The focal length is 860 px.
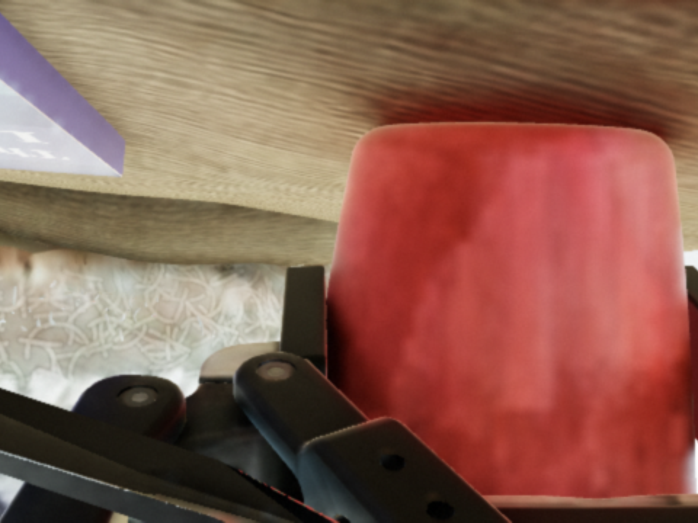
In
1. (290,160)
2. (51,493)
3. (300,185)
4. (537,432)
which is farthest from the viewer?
(300,185)

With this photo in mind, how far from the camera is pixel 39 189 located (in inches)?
14.99

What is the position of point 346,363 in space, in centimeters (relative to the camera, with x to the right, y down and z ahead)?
(0.0, 1.7, 14.1)

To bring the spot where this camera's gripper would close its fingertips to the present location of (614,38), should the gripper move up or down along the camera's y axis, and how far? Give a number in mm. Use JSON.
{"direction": "up", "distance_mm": 37}

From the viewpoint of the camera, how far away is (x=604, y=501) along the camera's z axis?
0.331 feet

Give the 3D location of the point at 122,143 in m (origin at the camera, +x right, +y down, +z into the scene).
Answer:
(-0.057, -0.030, 0.217)

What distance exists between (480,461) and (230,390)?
0.125 feet

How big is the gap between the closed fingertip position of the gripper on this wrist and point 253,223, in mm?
252

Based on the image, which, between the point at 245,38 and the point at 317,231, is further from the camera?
the point at 317,231

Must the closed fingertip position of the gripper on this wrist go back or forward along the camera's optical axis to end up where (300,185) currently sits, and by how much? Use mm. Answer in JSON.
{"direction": "forward", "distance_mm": 64}

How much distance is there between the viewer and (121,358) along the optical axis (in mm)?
403

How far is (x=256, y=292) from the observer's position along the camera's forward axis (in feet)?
1.454

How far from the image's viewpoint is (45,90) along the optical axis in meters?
0.153

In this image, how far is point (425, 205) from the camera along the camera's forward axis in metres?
0.132

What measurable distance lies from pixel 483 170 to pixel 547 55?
1.9 cm

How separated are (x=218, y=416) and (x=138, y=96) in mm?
79

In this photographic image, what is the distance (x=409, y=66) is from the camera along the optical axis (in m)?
0.132

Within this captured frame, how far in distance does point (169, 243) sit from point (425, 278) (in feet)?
0.969

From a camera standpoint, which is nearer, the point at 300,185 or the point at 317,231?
the point at 300,185

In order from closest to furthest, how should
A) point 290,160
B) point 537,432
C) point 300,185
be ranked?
point 537,432, point 290,160, point 300,185

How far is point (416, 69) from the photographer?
0.435 feet

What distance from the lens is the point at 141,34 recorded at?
13.3cm

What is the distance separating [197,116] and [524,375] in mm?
91

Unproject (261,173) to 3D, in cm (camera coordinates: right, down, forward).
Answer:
(-2.3, -2.3, 22.8)

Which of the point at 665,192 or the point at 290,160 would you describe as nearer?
the point at 665,192

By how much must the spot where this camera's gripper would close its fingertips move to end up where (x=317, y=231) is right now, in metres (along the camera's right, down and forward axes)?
(-0.042, -0.022, 0.252)

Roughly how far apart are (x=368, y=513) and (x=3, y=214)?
33.9cm
